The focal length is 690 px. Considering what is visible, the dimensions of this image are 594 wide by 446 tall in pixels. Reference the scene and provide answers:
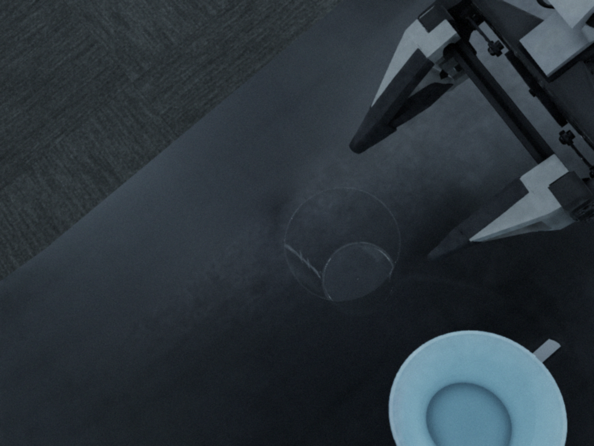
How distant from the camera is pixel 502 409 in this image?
18.47 inches

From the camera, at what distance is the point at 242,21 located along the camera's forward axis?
5.015ft

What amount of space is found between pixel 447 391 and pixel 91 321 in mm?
285

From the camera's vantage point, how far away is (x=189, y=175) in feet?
1.910

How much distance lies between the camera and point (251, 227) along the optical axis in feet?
1.821

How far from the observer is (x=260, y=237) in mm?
551

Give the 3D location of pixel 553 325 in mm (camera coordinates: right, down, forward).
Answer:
(180, 72, 484)

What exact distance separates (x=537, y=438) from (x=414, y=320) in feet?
0.429

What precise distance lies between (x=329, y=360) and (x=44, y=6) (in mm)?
1457

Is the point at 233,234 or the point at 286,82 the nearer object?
the point at 233,234

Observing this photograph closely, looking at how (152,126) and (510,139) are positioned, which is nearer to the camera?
(510,139)

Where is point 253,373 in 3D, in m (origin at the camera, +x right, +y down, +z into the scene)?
(-0.033, 0.112, 0.517)

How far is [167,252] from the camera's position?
563 mm

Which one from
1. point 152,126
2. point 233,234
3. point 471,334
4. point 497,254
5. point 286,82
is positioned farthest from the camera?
point 152,126

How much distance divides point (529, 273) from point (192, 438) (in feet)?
0.903

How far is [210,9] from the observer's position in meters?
1.557

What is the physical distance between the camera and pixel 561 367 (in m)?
0.474

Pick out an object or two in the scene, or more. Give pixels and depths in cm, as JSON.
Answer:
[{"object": "clear glass", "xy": [342, 245], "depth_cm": 52.8}]
